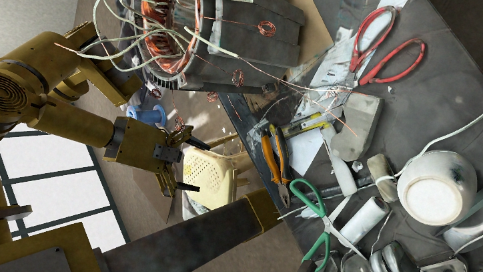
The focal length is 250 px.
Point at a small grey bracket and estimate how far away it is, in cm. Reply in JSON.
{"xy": [435, 270], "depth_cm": 42.3}
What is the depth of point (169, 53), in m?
0.458
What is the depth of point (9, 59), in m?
0.365
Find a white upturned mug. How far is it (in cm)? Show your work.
Position in the image: (427, 190)
Endpoints: (412, 161), (465, 214)
Size in pixels = √((465 - 412)² + (214 - 161)²) = 75 px
True size ≈ 9.9 cm
Distance = focal length · true size / size in pixels = 250 · 9.9 / 75 = 33.0 cm
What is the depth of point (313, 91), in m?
0.521
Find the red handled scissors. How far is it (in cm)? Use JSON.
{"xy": [355, 59], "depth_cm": 44.9}
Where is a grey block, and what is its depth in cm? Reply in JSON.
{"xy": [363, 123], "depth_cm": 43.9}
